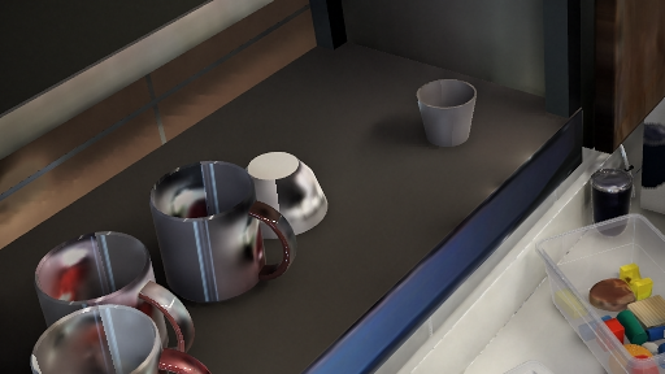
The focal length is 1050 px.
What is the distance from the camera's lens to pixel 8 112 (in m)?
0.50

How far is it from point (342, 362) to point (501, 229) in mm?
236

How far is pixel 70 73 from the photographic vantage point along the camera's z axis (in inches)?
20.83

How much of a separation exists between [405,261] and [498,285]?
884mm

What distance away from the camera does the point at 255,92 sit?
1.11m

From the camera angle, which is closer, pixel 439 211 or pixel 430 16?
pixel 439 211

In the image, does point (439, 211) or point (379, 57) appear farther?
point (379, 57)

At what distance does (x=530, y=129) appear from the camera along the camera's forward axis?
1.00 meters

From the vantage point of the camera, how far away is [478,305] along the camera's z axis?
5.458 ft

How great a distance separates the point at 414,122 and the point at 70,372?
0.45 metres

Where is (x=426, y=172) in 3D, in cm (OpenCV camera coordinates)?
(8.6, -1.4, 95.5)

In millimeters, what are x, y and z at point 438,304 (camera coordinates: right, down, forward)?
(90, 100, 892)

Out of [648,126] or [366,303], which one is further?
[648,126]

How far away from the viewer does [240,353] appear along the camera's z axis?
77.5cm

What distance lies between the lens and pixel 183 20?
1.885ft

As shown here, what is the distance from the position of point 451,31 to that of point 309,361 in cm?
46.8

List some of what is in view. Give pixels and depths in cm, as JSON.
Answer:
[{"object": "toy steak", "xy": [605, 290], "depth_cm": 177.1}, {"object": "toy yellow arch", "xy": [630, 270], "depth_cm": 179.1}, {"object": "small cup", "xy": [451, 99], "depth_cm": 100.5}, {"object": "mug", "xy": [198, 196], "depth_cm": 85.8}]

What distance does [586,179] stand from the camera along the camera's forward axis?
6.227ft
